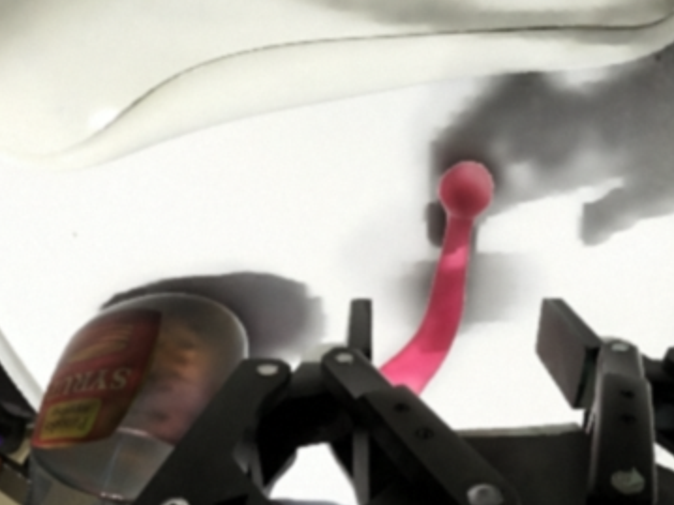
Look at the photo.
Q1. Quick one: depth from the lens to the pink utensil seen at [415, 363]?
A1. Approximately 23.4 cm.

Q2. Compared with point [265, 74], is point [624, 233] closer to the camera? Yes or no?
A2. no

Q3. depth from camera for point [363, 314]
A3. Roughly 15.2 cm from the viewpoint.

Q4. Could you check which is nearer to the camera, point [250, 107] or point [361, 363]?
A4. Looks like point [361, 363].

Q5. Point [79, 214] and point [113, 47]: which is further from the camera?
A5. Point [79, 214].

